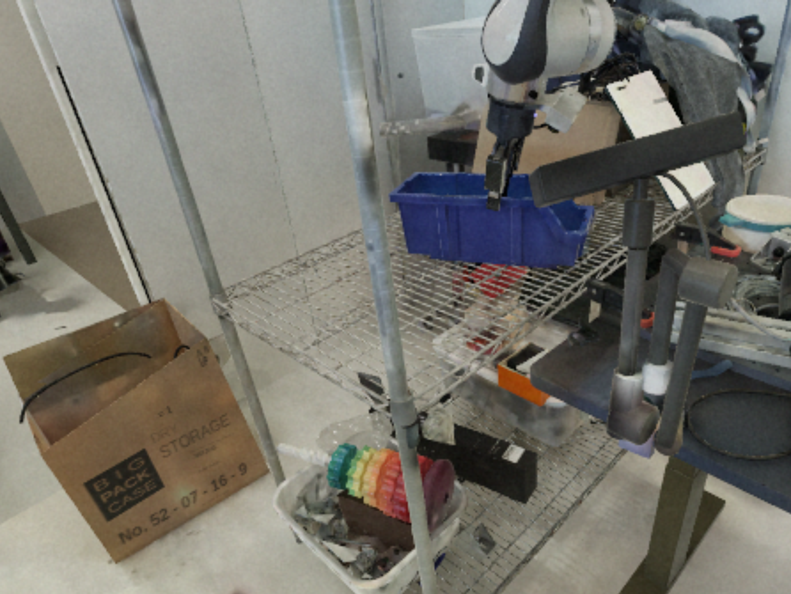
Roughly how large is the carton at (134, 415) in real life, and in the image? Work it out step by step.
Real span ≈ 58.6 cm
Opposite edges: (100, 321), (176, 528)
Span in pixels = √((176 − 100)² + (528 − 321)²) = 221 px
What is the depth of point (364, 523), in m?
1.21
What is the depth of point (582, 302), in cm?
165.1
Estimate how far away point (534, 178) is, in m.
0.45
